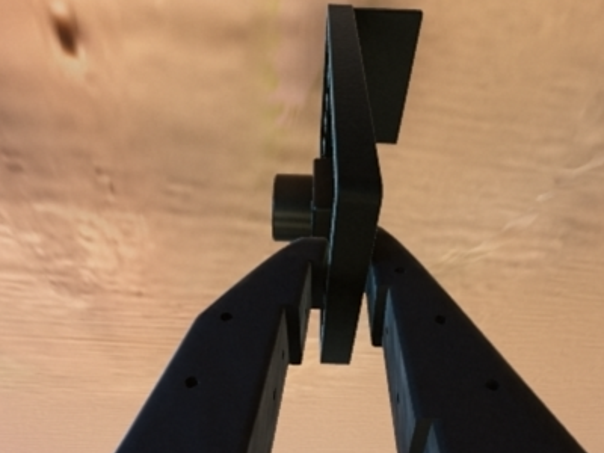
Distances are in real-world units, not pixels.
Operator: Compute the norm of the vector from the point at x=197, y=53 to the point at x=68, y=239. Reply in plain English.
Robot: Just about 105mm.
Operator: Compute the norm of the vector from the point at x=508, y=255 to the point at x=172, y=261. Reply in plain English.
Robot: Just about 154mm.
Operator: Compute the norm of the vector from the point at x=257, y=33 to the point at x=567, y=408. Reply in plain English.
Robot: Just about 377mm.
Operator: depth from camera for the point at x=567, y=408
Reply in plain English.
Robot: About 369mm from the camera.
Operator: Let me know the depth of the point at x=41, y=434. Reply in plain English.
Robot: 352mm or so.
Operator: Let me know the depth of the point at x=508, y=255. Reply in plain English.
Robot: 219mm from the camera.
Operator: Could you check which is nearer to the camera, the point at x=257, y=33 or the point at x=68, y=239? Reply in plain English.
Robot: The closer one is the point at x=257, y=33.
